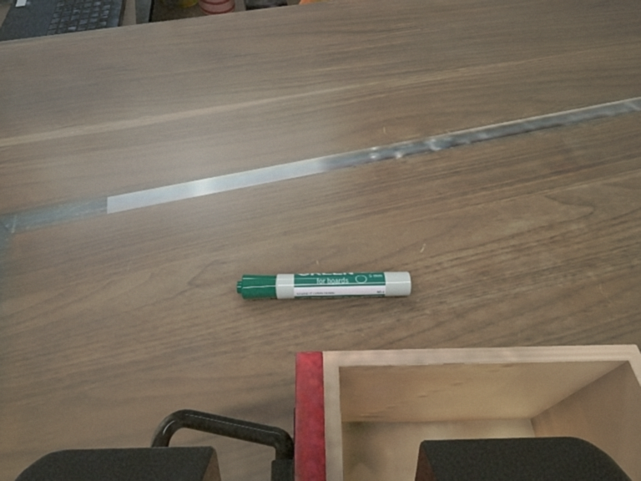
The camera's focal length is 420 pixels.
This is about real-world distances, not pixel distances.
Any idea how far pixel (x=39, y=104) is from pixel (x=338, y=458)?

45.5 centimetres.

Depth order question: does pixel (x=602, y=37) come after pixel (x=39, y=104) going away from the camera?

Yep.

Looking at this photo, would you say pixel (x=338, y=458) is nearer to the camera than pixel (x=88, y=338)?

Yep.

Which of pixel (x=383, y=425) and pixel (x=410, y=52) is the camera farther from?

Pixel (x=410, y=52).

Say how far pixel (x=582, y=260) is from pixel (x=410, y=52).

28.7 centimetres.

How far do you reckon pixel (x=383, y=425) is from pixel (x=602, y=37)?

51.9 centimetres.

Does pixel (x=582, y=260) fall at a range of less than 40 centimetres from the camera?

Yep.

